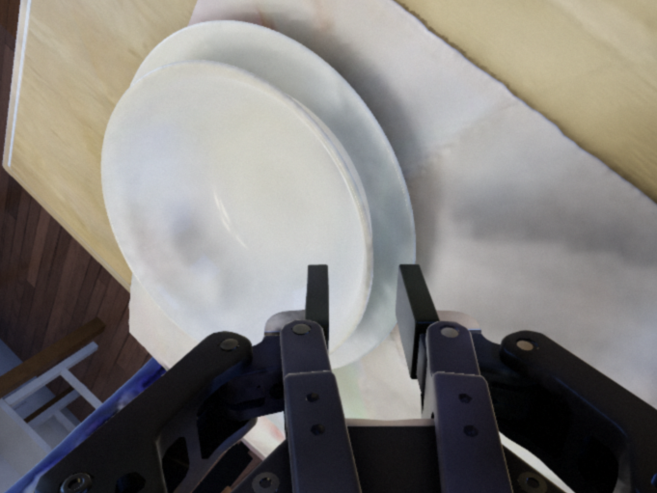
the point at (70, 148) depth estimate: 13 inches
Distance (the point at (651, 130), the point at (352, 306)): 5 inches
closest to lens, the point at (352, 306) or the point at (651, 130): The point at (651, 130)
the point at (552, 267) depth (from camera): 8 inches
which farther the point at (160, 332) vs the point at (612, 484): The point at (160, 332)
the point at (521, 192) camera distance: 8 inches
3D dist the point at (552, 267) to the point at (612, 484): 4 inches
